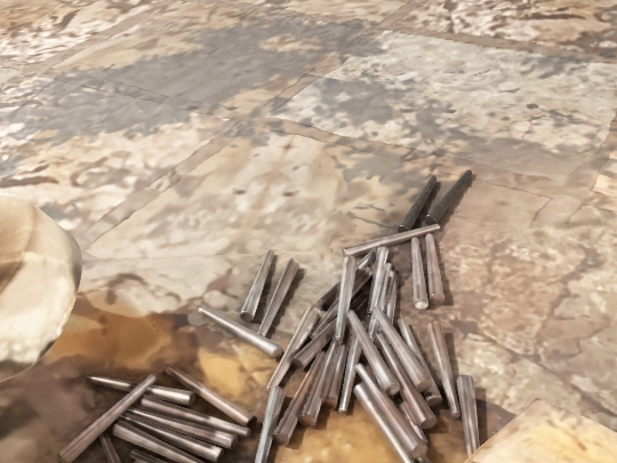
- the spot at (198, 384)-to-spot at (431, 177) depth gap (metres): 0.335
- the spot at (367, 263) vs the spot at (333, 407) closest: spot at (333, 407)
- the spot at (528, 456) depth (from camera) (metres): 0.748
- depth order the spot at (386, 402) vs the spot at (312, 319) - farther: spot at (312, 319)
